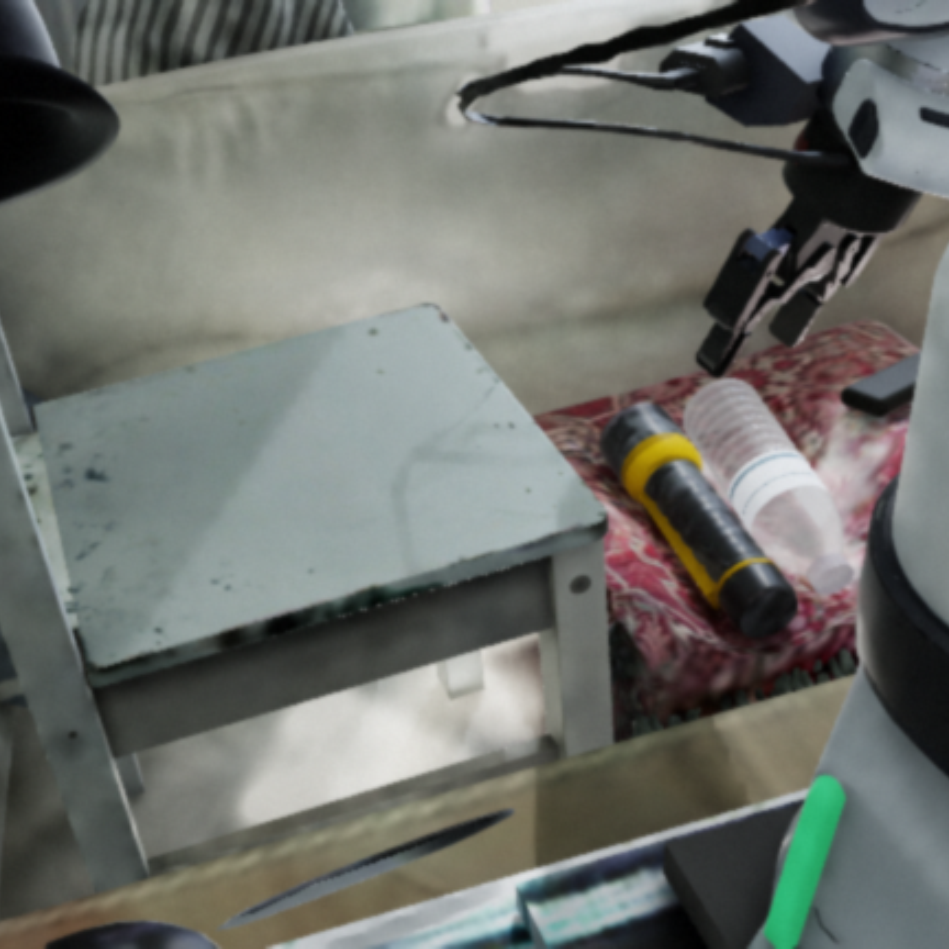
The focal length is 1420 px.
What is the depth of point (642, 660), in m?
0.930
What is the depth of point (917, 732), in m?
0.335
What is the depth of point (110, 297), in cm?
119.0
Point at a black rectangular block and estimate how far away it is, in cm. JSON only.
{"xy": [881, 396], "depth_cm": 105.6}
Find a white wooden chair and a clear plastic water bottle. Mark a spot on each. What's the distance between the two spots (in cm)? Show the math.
White wooden chair: pixel (139, 532), depth ≈ 74.4 cm
Clear plastic water bottle: pixel (780, 479), depth ≈ 101.6 cm
Offset across the image ≈ 42.6 cm
Depth offset = 101.6 − 74.4 = 27.2 cm
Total distance = √(offset across the image² + depth offset²) = √(42.6² + 27.2²) = 50.5 cm
